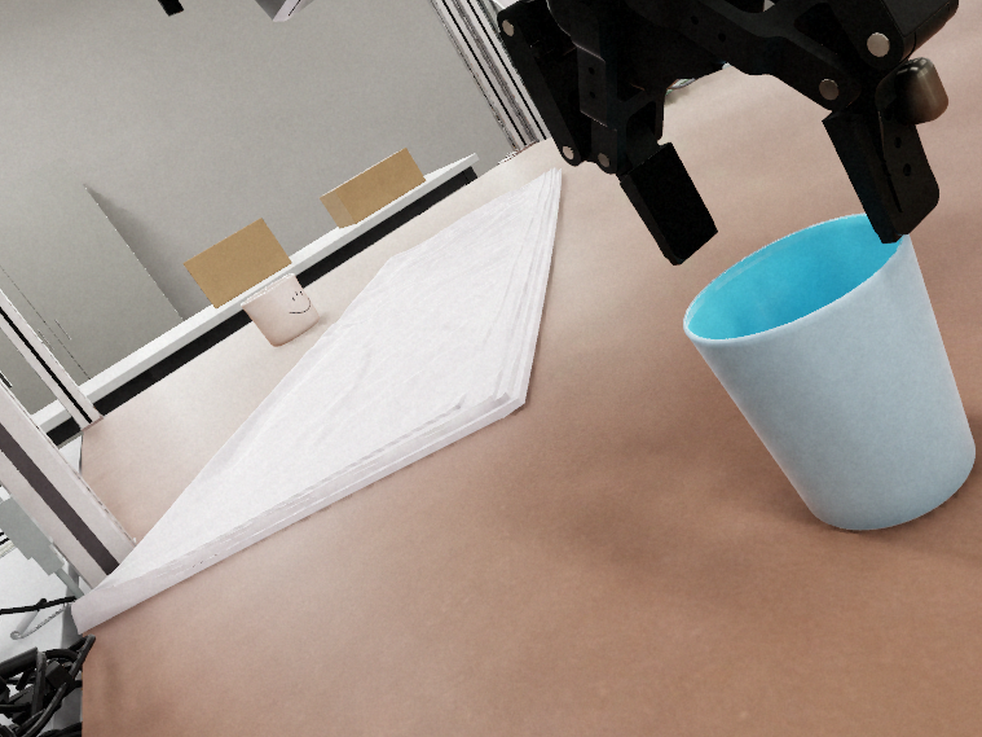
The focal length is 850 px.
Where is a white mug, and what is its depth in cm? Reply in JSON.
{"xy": [282, 298], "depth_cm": 129.0}
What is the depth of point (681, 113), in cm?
131.1
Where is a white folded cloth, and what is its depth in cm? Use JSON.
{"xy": [476, 342], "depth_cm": 67.6}
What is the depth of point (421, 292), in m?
1.007
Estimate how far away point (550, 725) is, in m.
0.267
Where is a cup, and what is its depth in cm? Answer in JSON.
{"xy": [850, 437], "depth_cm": 25.2}
